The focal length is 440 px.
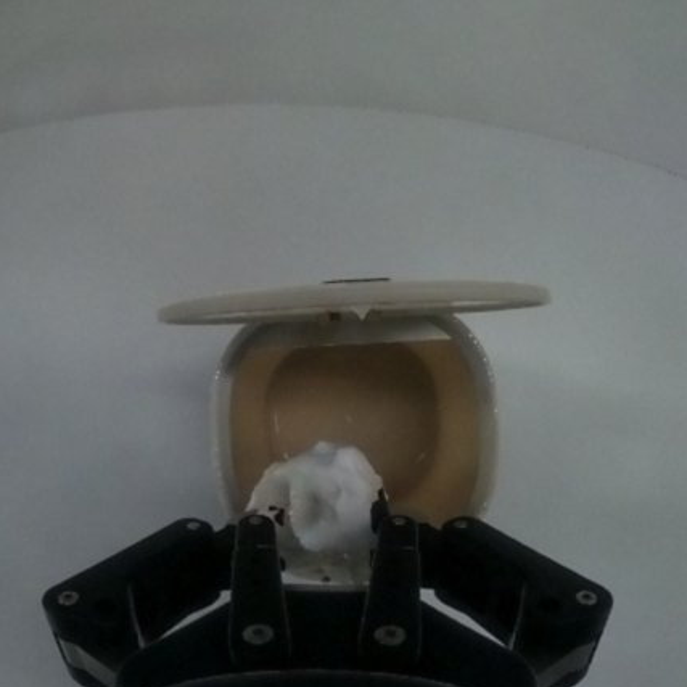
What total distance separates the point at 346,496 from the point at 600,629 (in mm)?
85

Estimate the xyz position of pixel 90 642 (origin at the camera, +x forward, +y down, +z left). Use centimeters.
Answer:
(7.0, 6.6, 5.6)

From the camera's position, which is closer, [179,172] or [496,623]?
[496,623]

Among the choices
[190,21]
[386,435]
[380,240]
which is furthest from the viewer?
[190,21]

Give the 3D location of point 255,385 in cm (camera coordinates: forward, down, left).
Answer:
(27.5, 2.6, 5.6)

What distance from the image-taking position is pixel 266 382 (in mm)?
303

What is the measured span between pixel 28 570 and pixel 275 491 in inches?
14.14

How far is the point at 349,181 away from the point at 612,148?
0.264 metres

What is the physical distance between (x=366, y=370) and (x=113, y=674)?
26.9 centimetres

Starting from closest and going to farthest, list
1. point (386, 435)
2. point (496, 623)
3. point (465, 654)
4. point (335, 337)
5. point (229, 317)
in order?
point (465, 654) → point (496, 623) → point (229, 317) → point (335, 337) → point (386, 435)

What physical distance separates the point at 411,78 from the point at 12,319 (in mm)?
436

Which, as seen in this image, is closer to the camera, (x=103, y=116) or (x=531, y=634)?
(x=531, y=634)

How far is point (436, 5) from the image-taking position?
1.222ft

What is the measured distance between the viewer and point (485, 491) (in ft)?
0.598

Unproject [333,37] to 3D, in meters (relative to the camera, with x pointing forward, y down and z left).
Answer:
(0.366, -0.303, 0.007)

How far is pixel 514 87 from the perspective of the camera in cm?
35.7

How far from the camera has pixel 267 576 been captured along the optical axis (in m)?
0.090

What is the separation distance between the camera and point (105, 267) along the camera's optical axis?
0.337m

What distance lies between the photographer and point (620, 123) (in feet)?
1.159

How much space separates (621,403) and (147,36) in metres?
0.598

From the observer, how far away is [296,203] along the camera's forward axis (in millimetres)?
341

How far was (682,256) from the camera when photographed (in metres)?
0.336

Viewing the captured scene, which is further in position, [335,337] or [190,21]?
[190,21]
